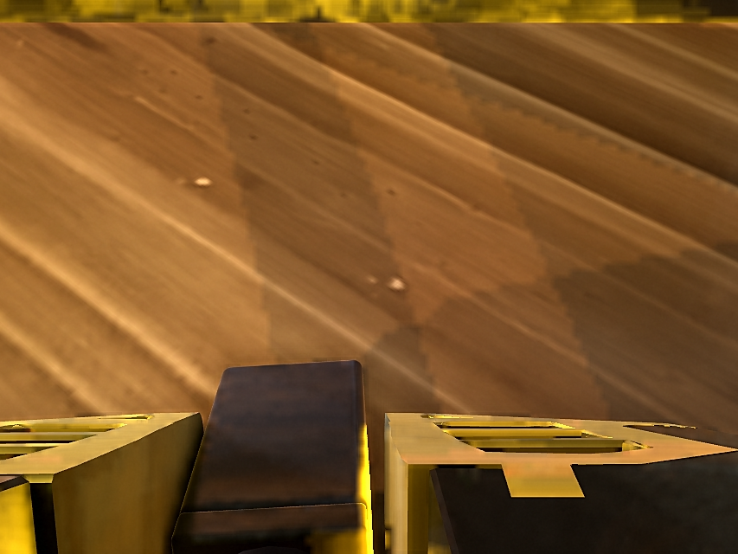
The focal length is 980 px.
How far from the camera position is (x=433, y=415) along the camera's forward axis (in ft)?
0.34

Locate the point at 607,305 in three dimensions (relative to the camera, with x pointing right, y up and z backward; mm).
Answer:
(36, -4, -147)

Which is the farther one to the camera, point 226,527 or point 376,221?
point 376,221

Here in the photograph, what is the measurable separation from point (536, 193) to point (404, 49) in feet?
0.16

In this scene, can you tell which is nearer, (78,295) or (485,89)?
(78,295)

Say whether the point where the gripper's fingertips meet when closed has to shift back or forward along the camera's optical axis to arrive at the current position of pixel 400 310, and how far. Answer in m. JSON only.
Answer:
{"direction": "forward", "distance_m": 0.034}

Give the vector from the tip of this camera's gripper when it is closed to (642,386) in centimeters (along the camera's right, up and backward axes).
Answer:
(4.6, 0.5, -2.4)

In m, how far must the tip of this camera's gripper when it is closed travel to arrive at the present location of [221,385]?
0.01

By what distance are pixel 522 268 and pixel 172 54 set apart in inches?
3.39

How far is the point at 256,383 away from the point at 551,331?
5.0 centimetres

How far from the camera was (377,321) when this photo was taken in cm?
14.4

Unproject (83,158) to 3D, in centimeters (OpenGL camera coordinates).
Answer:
(-5.0, 2.1, -17.0)

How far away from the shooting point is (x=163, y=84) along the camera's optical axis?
7.31 inches

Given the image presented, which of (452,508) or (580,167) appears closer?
(452,508)

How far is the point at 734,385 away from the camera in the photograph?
0.447 feet

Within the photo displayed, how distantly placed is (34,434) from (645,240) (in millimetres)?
108

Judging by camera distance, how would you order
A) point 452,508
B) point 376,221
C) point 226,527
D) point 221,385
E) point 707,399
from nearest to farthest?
point 452,508 → point 226,527 → point 221,385 → point 707,399 → point 376,221

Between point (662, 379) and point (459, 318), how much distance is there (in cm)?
3.0

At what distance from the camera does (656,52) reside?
193 mm

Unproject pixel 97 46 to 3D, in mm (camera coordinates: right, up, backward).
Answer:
(-54, 46, -195)

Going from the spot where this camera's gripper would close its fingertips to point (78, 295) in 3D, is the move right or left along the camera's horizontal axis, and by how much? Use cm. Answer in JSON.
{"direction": "left", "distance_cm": 3.6}

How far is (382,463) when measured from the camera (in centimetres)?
12.7

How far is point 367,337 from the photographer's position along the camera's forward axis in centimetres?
14.2

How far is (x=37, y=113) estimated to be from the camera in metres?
0.18

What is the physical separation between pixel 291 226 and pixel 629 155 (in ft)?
0.20

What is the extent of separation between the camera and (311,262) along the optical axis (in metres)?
0.15

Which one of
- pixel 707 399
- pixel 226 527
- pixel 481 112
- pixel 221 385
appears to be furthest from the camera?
pixel 481 112
